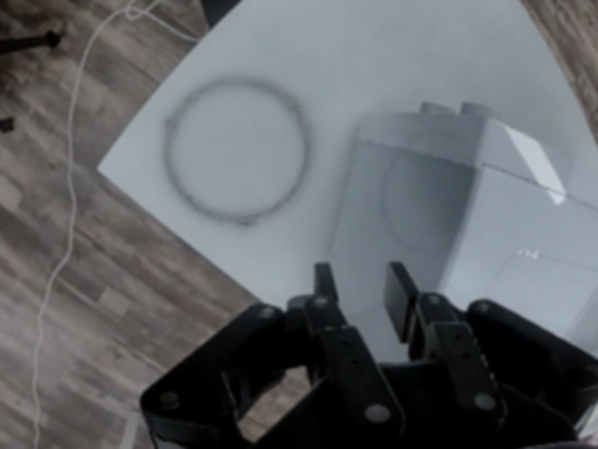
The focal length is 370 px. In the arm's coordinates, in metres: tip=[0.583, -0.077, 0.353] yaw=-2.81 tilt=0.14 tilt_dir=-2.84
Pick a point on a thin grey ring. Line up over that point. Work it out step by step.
Thin grey ring: pixel (295, 111)
Going straight down, the gripper lands at: (281, 175)
Offset right in the picture ≈ 0.016 m
Offset up in the picture ≈ 0.080 m
Picture right, in the arm's axes = (cos(yaw), sin(yaw)) = (cos(-2.81), sin(-2.81)) = (-0.946, -0.326)
Picture up, in the arm's axes = (-sin(yaw), cos(yaw)) = (0.326, -0.946)
Move = offset right · picture right + offset up · picture up = 0.016 · (-0.946, -0.326) + 0.080 · (0.326, -0.946) = (0.011, -0.081) m
New position = tip + move = (0.583, -0.077) + (0.011, -0.081) = (0.594, -0.158) m
Distance to move = √(0.011² + (-0.081)²) = 0.082 m
Lined up to begin with (within 0.02 m)? 0.082 ≥ 0.02, so no
